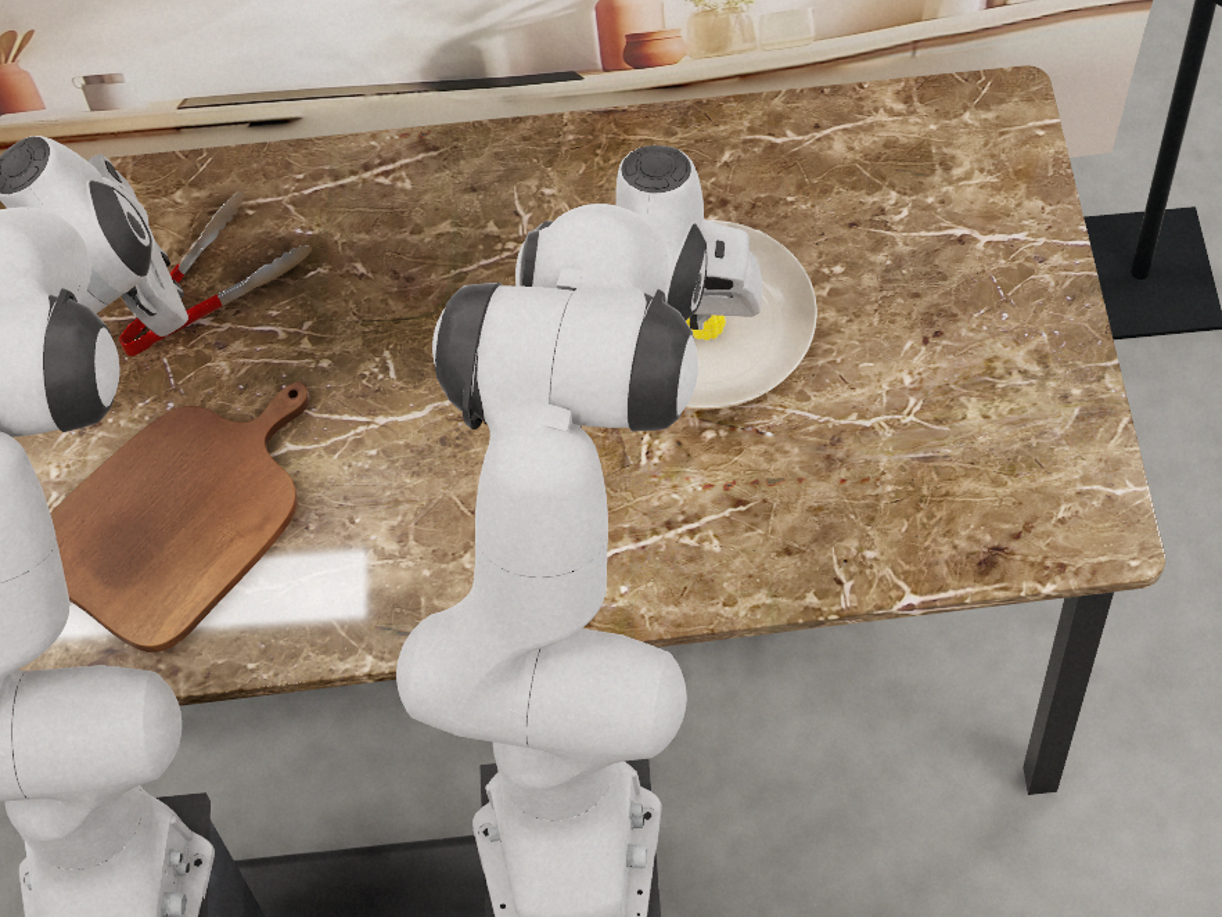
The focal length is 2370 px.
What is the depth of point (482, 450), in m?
2.63
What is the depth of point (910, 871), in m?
3.13
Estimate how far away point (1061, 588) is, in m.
2.55
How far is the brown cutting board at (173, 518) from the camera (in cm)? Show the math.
Real size: about 33.6 cm
Opposite edges: (83, 609), (305, 387)
Size in the image = sqrt((305 - 83)^2 + (609 - 387)^2) = 314 px
Depth = focal length * real size / size in the image = 2370 * 33.6 / 314 = 253.6 cm
